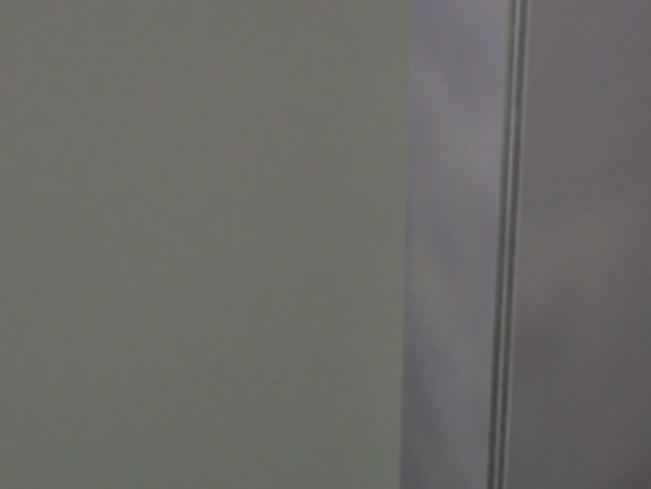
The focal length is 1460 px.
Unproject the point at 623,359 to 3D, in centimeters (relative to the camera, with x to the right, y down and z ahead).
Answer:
(32.0, 12.3, 158.2)

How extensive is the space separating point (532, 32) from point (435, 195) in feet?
0.873

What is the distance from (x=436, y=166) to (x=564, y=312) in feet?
0.682

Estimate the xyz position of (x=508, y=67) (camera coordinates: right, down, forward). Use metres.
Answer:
(0.178, -0.171, 1.419)

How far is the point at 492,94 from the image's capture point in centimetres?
145.7

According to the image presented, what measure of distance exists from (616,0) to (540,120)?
0.447 feet

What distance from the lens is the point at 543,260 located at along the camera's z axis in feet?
4.861

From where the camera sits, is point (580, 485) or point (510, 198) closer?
point (510, 198)

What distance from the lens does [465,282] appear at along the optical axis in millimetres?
1567

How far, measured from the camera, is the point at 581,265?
1.508 m

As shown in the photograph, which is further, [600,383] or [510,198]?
[600,383]

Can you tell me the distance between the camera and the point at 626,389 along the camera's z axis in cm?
160.0

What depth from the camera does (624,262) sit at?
5.038ft

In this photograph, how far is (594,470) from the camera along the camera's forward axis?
1619 millimetres

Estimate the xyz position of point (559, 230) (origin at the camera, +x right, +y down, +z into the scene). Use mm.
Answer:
(236, -15, 1478)

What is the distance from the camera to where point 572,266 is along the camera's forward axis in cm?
150.3

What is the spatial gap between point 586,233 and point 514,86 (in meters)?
0.181

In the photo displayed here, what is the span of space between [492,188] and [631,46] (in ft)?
0.640

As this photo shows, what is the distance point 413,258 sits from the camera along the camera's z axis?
5.439ft

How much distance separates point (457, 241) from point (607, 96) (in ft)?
0.754
